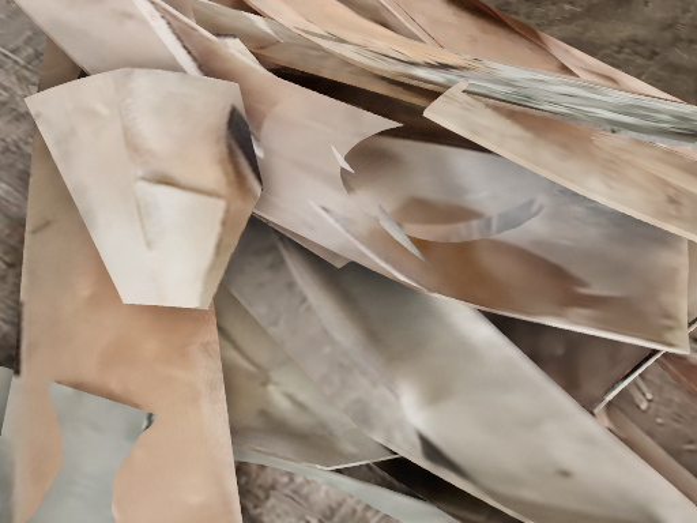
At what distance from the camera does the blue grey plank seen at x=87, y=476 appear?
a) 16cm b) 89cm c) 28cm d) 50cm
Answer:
c
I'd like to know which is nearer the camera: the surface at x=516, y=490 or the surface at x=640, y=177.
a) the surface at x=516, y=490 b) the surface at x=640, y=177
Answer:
a
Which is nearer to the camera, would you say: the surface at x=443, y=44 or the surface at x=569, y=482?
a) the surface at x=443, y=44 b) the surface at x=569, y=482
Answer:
b
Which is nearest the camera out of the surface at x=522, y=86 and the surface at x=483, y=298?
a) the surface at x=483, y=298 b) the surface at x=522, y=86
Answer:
a
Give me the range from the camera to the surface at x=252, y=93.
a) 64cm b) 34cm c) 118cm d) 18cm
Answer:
b
